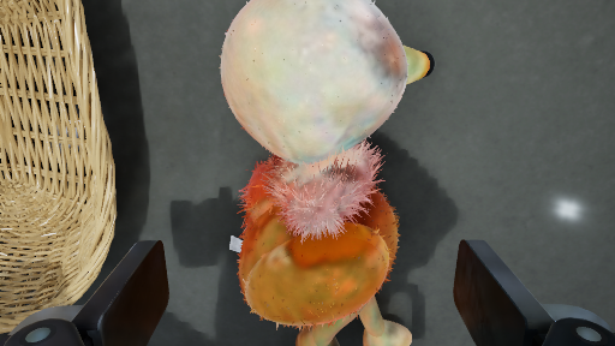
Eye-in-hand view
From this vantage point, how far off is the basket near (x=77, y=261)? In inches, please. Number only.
9.0
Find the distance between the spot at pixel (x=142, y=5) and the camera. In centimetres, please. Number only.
22.0
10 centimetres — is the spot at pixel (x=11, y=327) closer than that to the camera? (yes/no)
no
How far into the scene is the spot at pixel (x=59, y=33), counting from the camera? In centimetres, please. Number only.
22.0
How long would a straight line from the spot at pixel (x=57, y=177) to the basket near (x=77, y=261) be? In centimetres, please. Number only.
5.3
